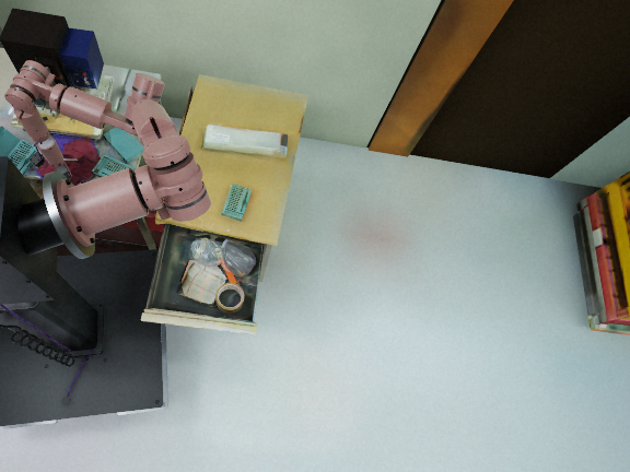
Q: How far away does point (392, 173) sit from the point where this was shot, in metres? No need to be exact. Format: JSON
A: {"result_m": 2.5}
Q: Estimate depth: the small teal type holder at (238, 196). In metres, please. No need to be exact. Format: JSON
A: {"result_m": 1.6}
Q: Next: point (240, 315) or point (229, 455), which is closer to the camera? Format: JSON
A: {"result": "point (240, 315)"}
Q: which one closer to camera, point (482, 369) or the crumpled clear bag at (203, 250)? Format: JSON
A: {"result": "crumpled clear bag at (203, 250)"}
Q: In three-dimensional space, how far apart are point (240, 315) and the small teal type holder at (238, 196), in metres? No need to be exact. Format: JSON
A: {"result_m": 0.4}
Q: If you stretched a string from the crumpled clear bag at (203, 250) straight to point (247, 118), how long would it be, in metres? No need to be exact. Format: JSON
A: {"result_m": 0.5}
